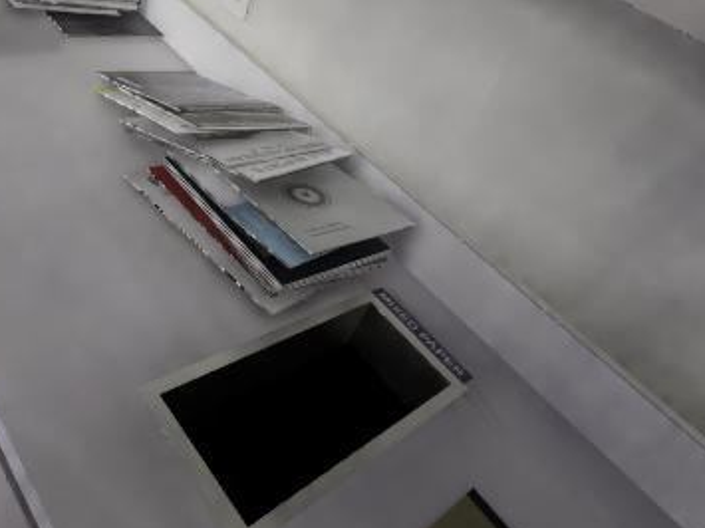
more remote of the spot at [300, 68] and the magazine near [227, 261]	the spot at [300, 68]
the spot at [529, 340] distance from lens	0.811 metres
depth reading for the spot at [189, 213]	0.795 metres
